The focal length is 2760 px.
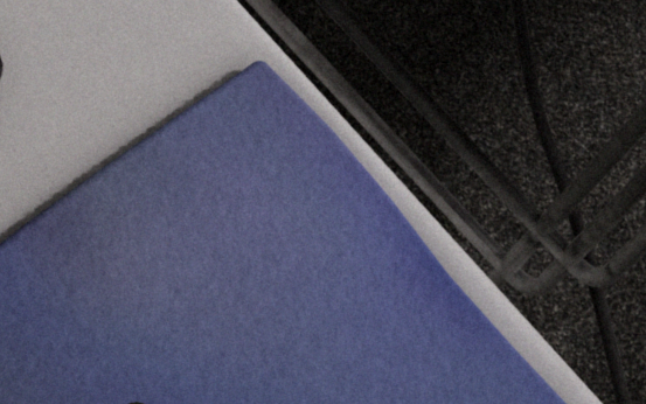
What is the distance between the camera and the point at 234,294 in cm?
59.1

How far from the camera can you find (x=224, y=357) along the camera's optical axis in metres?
0.58

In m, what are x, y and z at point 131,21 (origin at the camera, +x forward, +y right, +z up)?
(0.614, -0.043, 0.040)

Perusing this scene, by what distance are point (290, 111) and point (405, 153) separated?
984 millimetres

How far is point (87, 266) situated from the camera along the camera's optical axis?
583mm

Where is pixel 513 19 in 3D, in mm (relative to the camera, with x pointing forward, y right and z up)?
(1652, 113, 109)

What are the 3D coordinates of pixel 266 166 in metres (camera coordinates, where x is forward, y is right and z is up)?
(0.605, -0.012, 0.008)

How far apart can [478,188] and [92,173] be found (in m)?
1.08

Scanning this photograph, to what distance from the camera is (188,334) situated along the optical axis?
58.4cm

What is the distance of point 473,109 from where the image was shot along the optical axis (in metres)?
1.69

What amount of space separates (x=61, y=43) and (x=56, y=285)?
0.06m

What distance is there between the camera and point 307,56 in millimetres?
1600

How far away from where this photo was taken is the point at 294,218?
1.976 feet

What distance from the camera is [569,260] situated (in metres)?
1.54

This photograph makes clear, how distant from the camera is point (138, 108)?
607 millimetres
